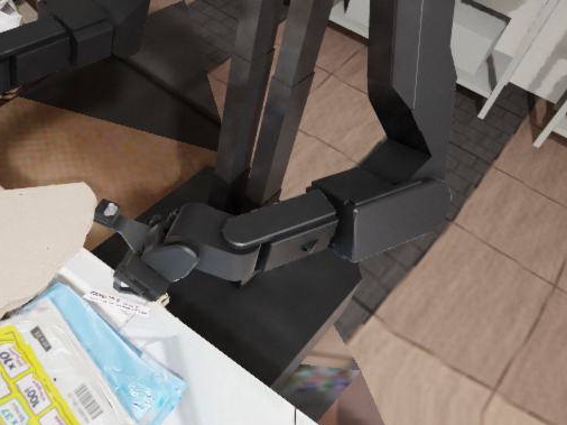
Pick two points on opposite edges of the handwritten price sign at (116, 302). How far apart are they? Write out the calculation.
Real span: about 10.5 cm
Opposite edges: (87, 293), (149, 312)
Span in the image = sqrt((149 - 87)^2 + (312 - 293)^2) = 65 px
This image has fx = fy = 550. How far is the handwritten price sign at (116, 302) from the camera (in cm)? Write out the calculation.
Distance from the camera = focal length * real span / span in the image = 550 * 10.5 / 65 = 88.8 cm
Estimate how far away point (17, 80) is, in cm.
86.8
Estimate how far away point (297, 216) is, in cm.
67.5
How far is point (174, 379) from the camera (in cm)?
79.5
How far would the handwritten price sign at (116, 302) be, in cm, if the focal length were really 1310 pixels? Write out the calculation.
Distance from the camera = focal length * real span / span in the image = 1310 * 10.5 / 65 = 211.6 cm
